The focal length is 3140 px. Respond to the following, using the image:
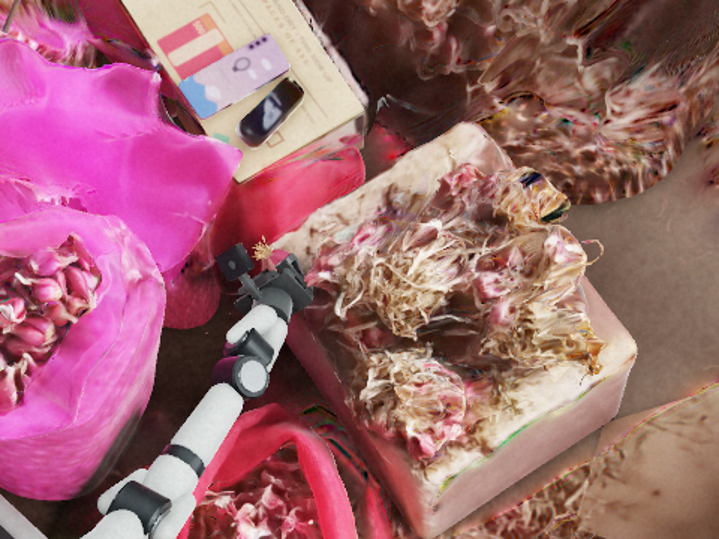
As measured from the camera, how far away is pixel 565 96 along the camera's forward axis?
16.000ft

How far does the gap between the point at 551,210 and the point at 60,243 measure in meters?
0.708

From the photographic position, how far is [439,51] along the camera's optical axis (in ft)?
16.190

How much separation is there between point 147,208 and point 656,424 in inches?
33.55

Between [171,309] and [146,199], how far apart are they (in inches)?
6.96

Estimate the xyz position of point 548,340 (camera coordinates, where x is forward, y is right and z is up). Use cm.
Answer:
(443.3, 26.7, -10.0)

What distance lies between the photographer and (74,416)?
4.349 meters

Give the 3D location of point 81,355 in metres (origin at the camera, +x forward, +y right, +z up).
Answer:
(4.416, -0.391, -0.121)

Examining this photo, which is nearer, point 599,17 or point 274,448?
point 274,448

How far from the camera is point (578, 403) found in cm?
461.7

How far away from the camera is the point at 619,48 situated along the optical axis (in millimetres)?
4926

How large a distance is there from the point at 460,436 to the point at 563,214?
0.353 metres

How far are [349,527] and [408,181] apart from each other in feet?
1.749

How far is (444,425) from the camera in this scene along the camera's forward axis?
4.520 meters

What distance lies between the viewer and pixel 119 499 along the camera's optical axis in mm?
4248

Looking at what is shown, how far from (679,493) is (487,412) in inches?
16.69

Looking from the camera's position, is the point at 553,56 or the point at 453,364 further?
the point at 553,56

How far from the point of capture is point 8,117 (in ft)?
15.545

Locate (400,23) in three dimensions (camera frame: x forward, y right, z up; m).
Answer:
(4.900, 0.064, 0.384)

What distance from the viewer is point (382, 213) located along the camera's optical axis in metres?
4.667

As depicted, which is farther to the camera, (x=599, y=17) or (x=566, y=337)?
(x=599, y=17)
